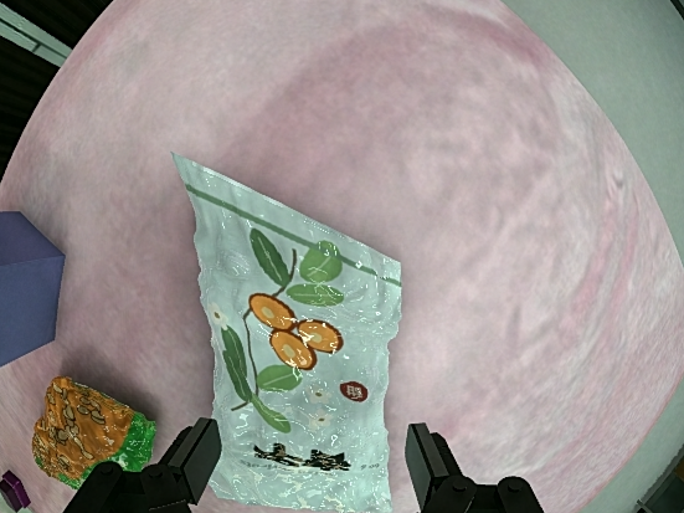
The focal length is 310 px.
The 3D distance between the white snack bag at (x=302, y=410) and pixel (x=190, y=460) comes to 59 mm.
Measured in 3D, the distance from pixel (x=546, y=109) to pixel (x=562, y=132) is 19 mm.
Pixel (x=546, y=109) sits 163 mm from the camera.
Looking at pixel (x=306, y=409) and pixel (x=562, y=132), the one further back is pixel (x=562, y=132).
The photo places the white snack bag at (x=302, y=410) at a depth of 135 mm.
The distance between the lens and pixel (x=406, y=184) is 165 mm.
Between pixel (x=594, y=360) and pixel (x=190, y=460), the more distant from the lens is pixel (x=594, y=360).
